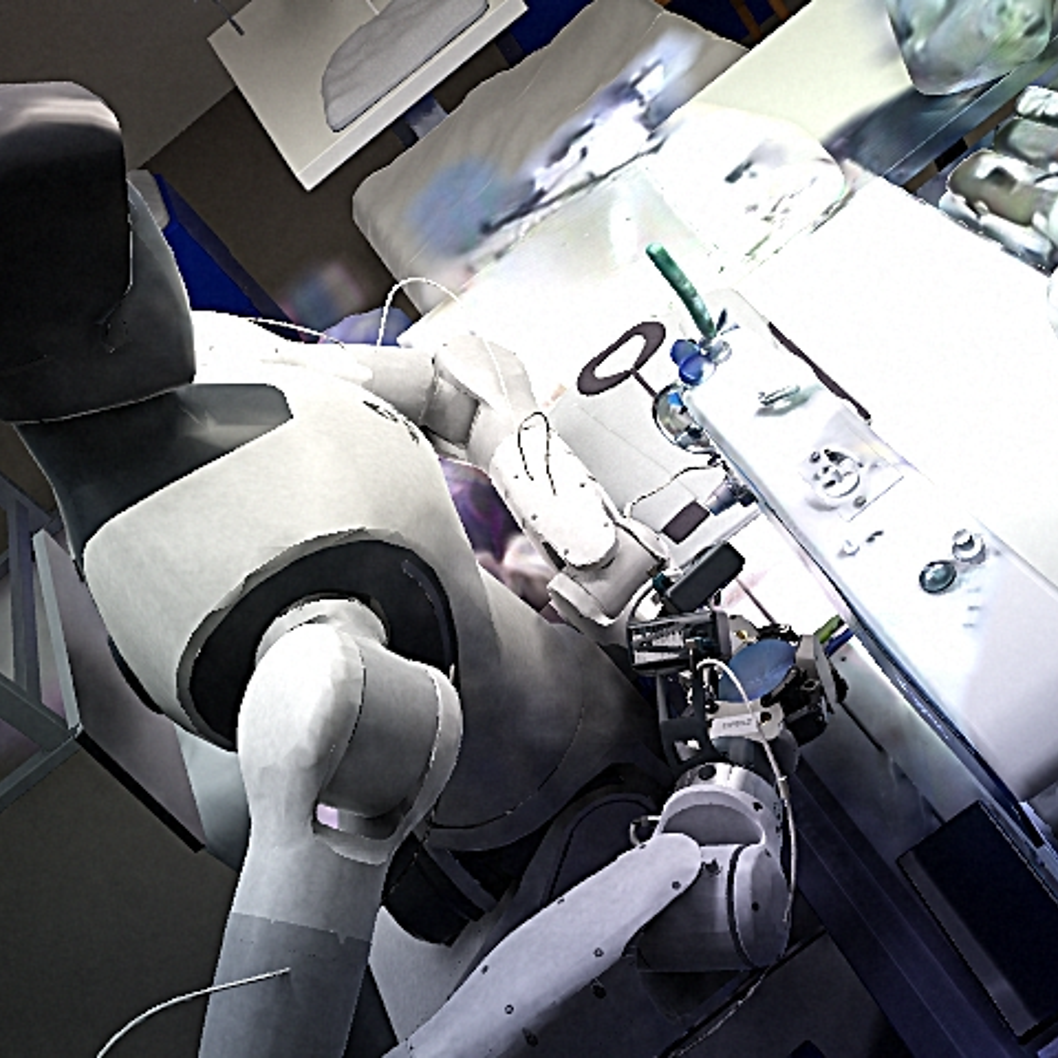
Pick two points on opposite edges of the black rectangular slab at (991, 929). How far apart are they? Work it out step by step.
Physical span ≈ 7.8 cm
Edge pixels: (956, 955), (1051, 887)
Span in the image = √((1051 − 956)² + (955 − 887)²) = 117 px
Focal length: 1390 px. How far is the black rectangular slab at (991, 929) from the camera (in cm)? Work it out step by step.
Distance = focal length × physical span ÷ span in the image = 1390 × 7.8 ÷ 117 = 92.7 cm
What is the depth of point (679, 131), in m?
1.838
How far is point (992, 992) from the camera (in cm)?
91.4
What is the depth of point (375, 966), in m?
1.517
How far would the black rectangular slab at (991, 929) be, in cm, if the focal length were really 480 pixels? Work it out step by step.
Distance = focal length × physical span ÷ span in the image = 480 × 7.8 ÷ 117 = 32.0 cm
